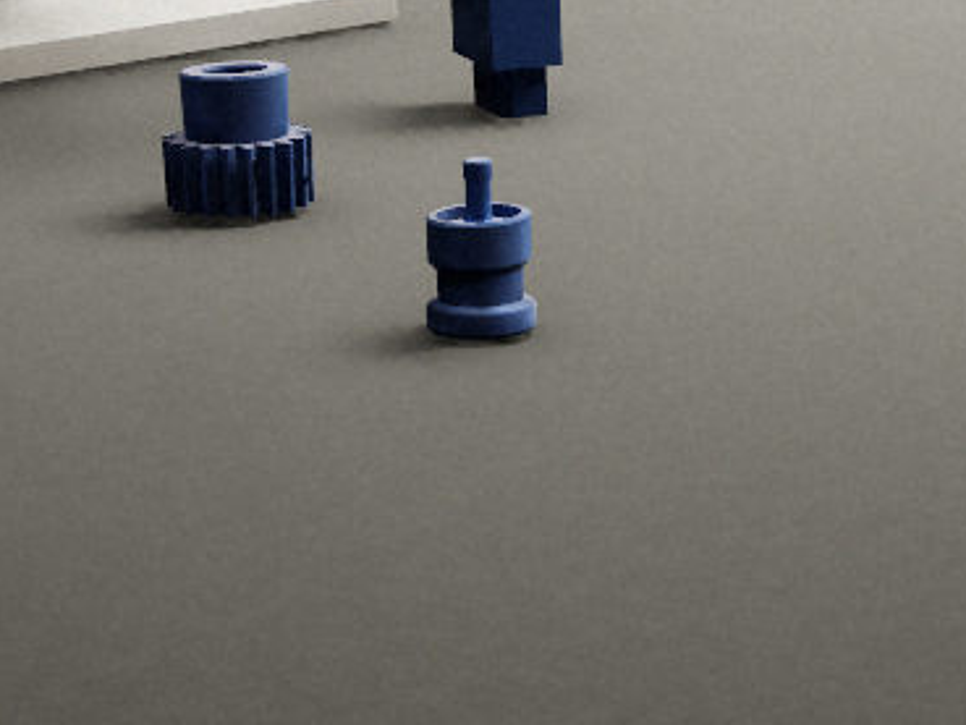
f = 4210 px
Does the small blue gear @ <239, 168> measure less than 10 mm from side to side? No.
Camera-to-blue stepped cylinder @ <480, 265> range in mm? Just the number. 532
